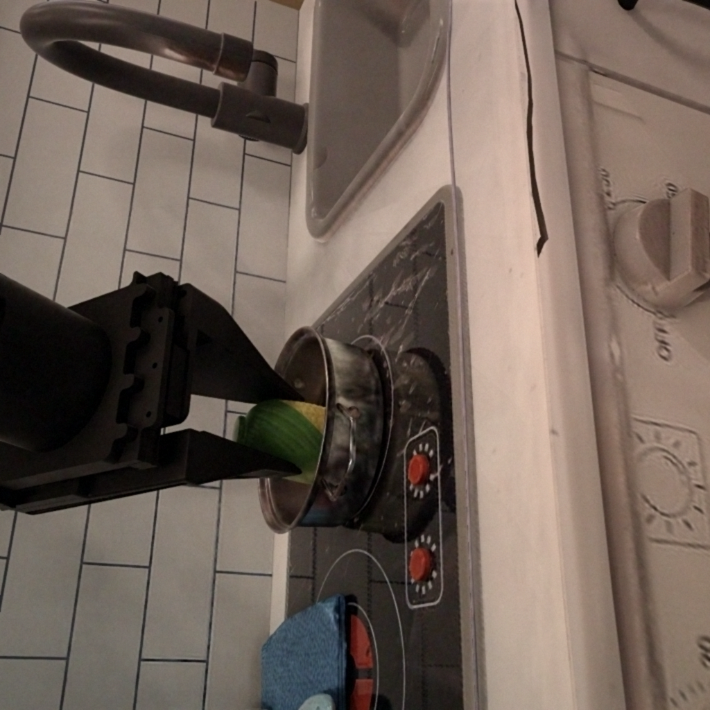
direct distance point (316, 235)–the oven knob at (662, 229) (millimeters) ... 239
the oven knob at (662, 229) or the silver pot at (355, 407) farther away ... silver pot
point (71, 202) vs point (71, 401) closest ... point (71, 401)
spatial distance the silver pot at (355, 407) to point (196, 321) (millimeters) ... 77
